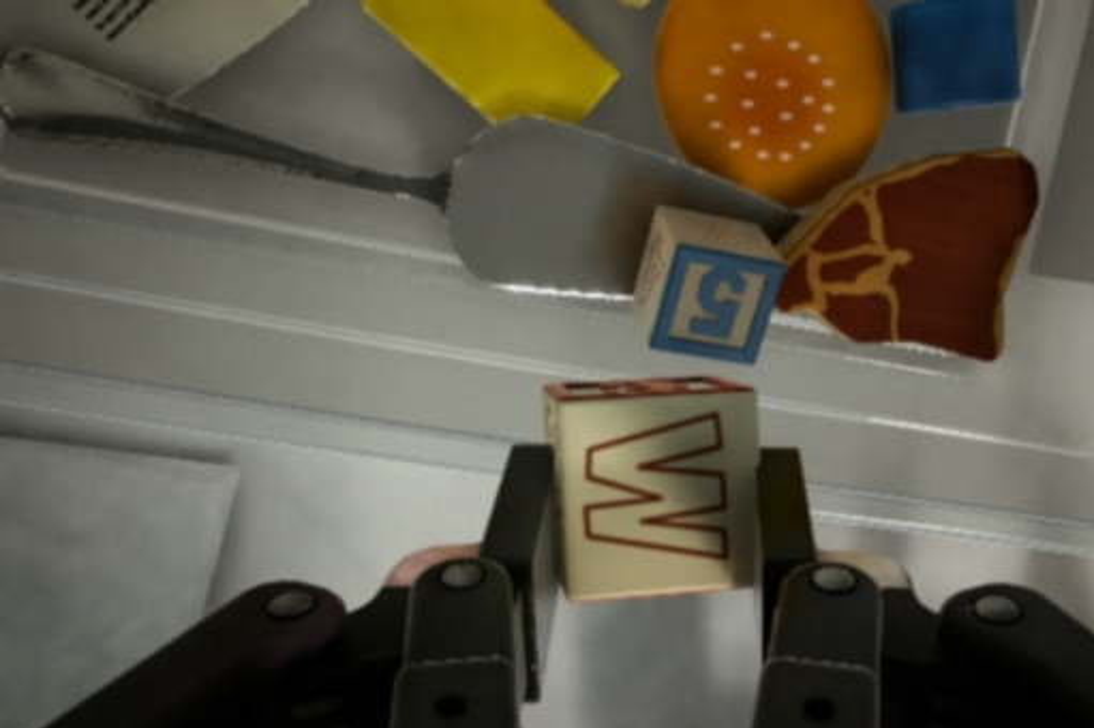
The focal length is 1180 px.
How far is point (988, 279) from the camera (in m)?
0.341
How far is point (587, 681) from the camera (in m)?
0.354
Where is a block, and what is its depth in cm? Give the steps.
Position in the image: (634, 469)
Edge pixels: (648, 379), (660, 595)
Span in pixels = √((660 − 648)² + (595 − 379)²) = 216 px
Real span ≈ 3.3 cm
Distance from the camera = focal length × real span / span in pixels = 1180 × 3.3 / 216 = 18.0 cm
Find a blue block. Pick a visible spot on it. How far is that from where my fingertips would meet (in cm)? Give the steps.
Where the fingertips would meet: at (656, 502), depth ≈ 18.7 cm
Blue block: at (975, 52), depth ≈ 31.6 cm
Ahead = object depth − fingertip depth = 31.6 − 18.7 = 12.9 cm
Right of the fingertips ≈ 8.2 cm
Down from the fingertips ≈ -10.7 cm
Total distance = √(ahead² + right² + down²) = √(12.9² + 8.2² + (-10.7)²) = 18.7 cm
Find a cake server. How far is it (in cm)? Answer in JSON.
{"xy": [540, 170], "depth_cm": 30.9}
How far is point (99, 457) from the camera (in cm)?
31.1
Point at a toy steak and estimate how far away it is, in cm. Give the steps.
Position in the image: (876, 273)
Edge pixels: (889, 342), (917, 154)
Span in pixels = √((917 − 889)² + (342 − 154)²) = 190 px
Real span ≈ 5.3 cm
Distance from the camera = focal length × real span / span in pixels = 1180 × 5.3 / 190 = 32.9 cm
